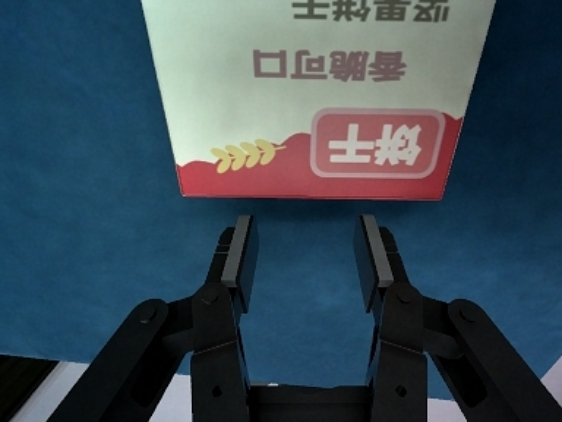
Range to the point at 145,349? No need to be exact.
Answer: The camera sees the point at 145,349 at a depth of 0.08 meters.
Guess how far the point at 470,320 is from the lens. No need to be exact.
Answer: From the lens, the point at 470,320 is about 0.08 meters away.
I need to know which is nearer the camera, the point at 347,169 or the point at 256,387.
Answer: Out of the point at 347,169 and the point at 256,387, closest to the camera is the point at 256,387.
